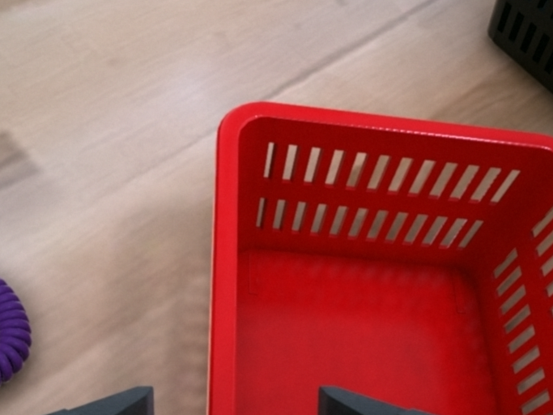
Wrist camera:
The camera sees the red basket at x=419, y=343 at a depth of 27.2 cm.
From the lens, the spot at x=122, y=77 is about 31.5 cm away.
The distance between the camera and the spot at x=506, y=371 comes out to 26.5 cm.
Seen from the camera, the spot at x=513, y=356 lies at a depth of 26.3 cm.
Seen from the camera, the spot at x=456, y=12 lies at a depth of 37.8 cm.
